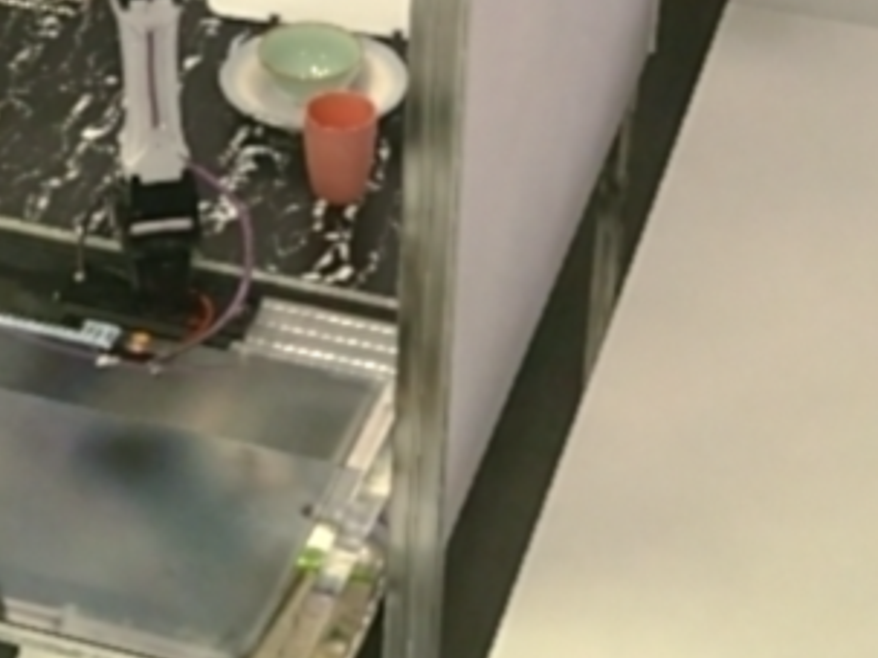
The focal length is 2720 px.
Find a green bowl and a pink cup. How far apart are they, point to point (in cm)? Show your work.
Green bowl: pixel (331, 65), depth ≈ 311.2 cm
Pink cup: pixel (340, 160), depth ≈ 288.2 cm
Offset across the image ≈ 10.1 cm
Depth offset = 311.2 - 288.2 = 23.0 cm
Total distance = √(offset across the image² + depth offset²) = √(10.1² + 23.0²) = 25.1 cm
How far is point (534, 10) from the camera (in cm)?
259.3
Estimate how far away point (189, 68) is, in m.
3.151
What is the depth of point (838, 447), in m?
2.629
